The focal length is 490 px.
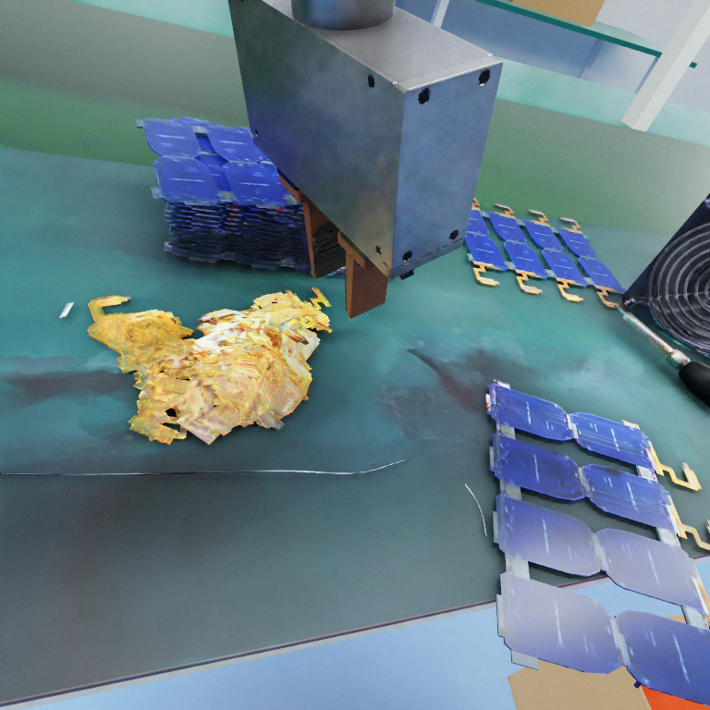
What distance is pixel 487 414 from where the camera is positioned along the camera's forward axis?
30.3 centimetres

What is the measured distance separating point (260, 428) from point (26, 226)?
21.4 centimetres

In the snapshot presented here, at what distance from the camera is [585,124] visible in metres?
0.954

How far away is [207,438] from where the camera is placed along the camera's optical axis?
239 millimetres

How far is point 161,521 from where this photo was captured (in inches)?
8.21

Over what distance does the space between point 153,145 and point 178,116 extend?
20.7 cm

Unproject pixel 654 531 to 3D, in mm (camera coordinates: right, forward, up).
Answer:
(169, 276, -99)

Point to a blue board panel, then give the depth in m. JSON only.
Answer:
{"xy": [665, 567], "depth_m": 0.256}

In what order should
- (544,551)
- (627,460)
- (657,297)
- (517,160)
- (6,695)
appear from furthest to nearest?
1. (517,160)
2. (657,297)
3. (627,460)
4. (544,551)
5. (6,695)

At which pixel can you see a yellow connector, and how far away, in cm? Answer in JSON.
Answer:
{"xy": [286, 327], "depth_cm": 29.5}

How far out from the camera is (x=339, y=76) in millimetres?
185

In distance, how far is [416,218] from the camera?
203mm

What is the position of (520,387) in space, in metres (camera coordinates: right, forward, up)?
(0.112, 0.334, -0.022)

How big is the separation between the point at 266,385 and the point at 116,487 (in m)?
0.086

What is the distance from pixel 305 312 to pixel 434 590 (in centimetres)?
17.9

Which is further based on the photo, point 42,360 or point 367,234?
point 42,360

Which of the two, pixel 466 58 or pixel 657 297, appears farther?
pixel 657 297

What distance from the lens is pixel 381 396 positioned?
294mm

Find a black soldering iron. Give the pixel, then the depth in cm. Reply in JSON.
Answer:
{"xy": [697, 376], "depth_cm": 36.9}

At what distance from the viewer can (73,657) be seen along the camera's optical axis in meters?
0.169
